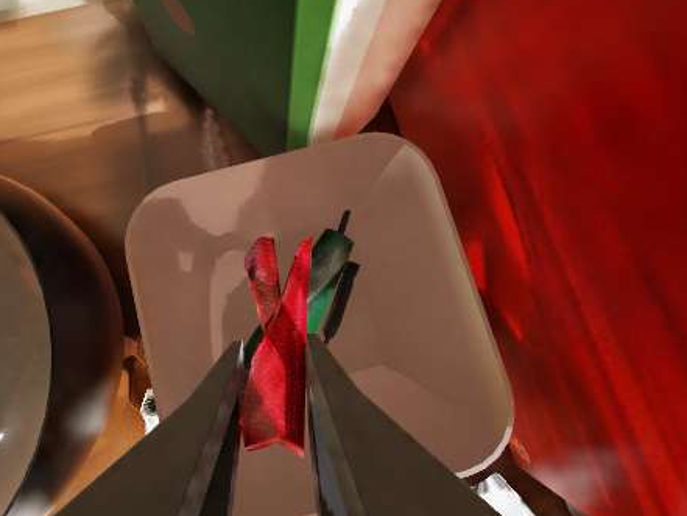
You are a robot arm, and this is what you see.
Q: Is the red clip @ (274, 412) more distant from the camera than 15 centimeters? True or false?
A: False
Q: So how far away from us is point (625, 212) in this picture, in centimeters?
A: 9.5 centimeters
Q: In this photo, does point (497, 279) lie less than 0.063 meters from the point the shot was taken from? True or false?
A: False
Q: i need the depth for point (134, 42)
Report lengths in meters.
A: 0.165 meters
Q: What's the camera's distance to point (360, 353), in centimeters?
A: 17.3 centimeters
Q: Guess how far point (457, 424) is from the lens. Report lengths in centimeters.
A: 13.2 centimeters
